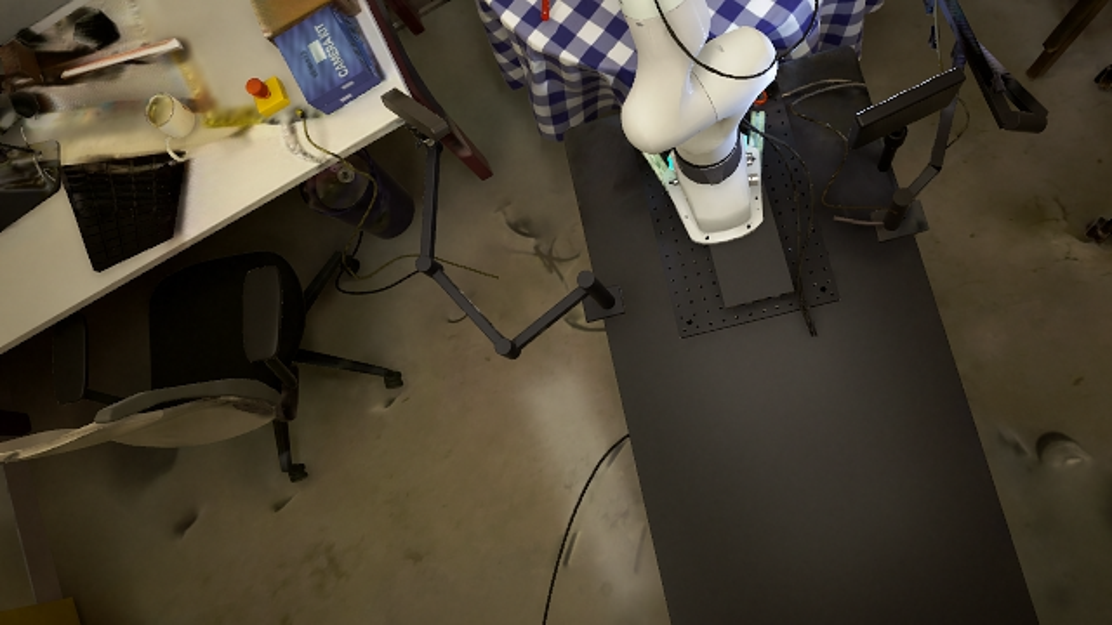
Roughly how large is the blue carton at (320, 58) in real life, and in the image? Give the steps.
Real size ≈ 16.0 cm
Edge pixels: (291, 74), (354, 41)
Apparent size = √((354 - 291)² + (74 - 41)²) = 71 px
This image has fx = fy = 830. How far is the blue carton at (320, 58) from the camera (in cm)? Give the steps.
Depth = focal length · real size / apparent size = 830 · 16.0 / 71 = 187.0 cm
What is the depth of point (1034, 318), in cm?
214.1
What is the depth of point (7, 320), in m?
2.014
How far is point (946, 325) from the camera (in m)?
2.190
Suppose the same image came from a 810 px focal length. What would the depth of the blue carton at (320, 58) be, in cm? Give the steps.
Depth = focal length · real size / apparent size = 810 · 16.0 / 71 = 182.5 cm
